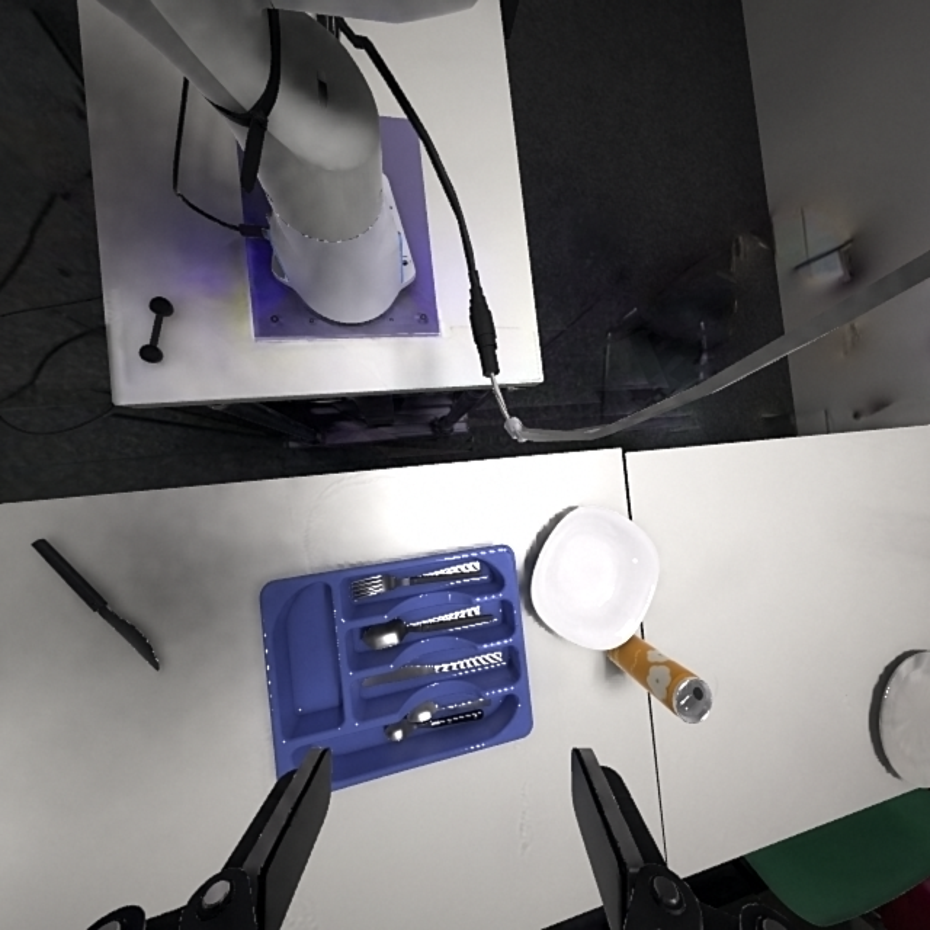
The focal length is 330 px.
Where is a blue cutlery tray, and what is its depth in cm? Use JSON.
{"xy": [317, 650], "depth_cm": 47.2}
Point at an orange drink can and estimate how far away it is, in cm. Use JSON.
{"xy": [643, 669], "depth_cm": 47.3}
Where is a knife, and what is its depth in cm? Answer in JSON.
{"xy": [131, 638], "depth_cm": 42.8}
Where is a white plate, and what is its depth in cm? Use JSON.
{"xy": [612, 565], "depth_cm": 56.4}
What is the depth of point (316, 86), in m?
0.224
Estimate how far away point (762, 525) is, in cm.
63.2
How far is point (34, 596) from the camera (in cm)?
41.5
